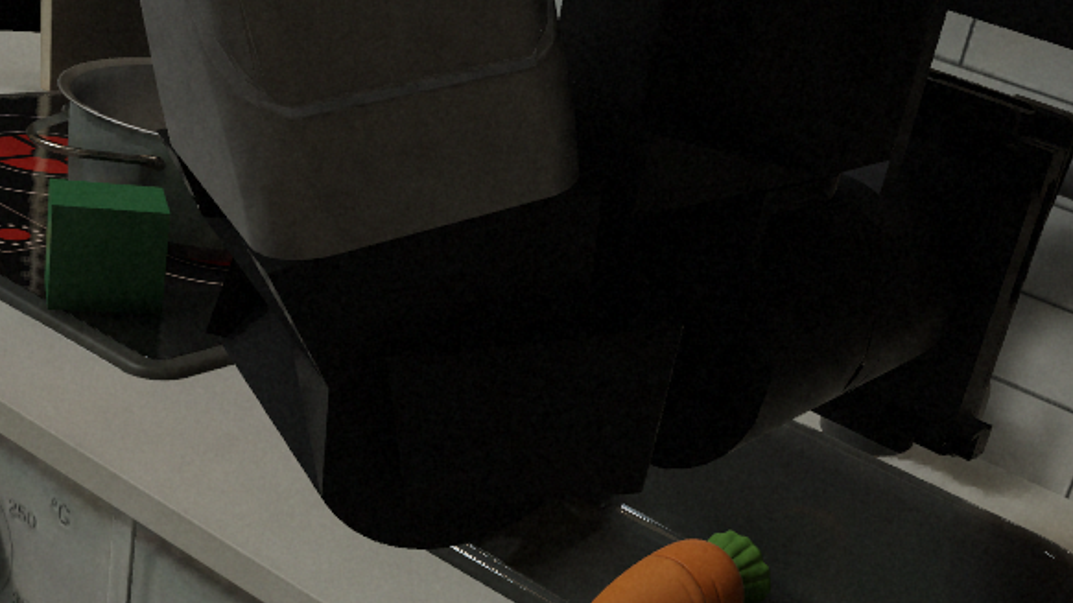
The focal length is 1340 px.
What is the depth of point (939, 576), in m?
0.498
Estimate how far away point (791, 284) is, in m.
0.274
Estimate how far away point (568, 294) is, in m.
0.233
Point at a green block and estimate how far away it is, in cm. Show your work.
Position in the image: (122, 255)
Edges: (104, 311), (109, 182)
Size in pixels = sqrt((109 - 104)**2 + (311 - 182)**2) = 129 px
Real size ~ 4.6 cm
Distance from the camera = focal length * real size / size in pixels = 1340 * 4.6 / 129 = 47.8 cm
